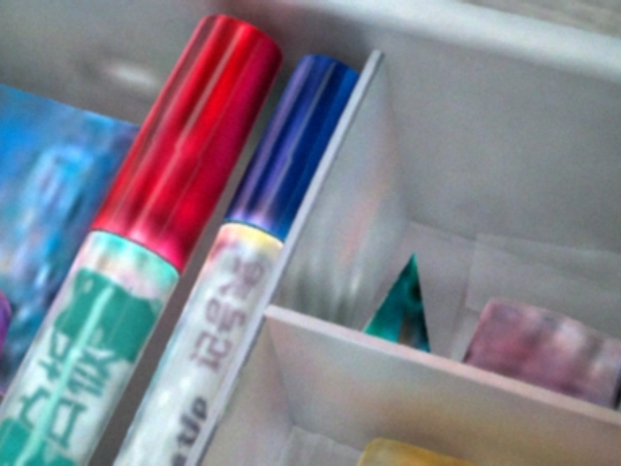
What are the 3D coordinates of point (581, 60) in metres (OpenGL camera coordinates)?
(0.041, 0.026, -0.289)

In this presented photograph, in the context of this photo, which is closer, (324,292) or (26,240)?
(324,292)

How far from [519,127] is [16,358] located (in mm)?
96

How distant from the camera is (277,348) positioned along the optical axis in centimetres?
29.6

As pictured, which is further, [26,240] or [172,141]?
[26,240]

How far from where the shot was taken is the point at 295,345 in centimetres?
29.3

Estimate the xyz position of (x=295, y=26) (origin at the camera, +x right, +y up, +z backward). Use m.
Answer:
(-0.003, 0.034, -0.311)

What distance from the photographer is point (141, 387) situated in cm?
33.1

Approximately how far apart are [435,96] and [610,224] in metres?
0.037

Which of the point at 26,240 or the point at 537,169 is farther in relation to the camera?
the point at 26,240

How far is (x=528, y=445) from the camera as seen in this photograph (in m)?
0.286

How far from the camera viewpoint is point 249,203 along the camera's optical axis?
30.1 cm

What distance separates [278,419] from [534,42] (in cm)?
7.3

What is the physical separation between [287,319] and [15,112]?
0.294 ft

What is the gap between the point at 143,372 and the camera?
13.10 inches

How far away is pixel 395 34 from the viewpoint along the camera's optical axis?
0.988ft

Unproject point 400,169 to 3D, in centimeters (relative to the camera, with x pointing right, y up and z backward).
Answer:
(1.6, 1.1, -32.9)

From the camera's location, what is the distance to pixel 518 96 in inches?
11.82

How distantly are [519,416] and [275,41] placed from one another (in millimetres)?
78

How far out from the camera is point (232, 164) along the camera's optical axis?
0.308m

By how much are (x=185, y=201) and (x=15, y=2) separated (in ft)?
0.208
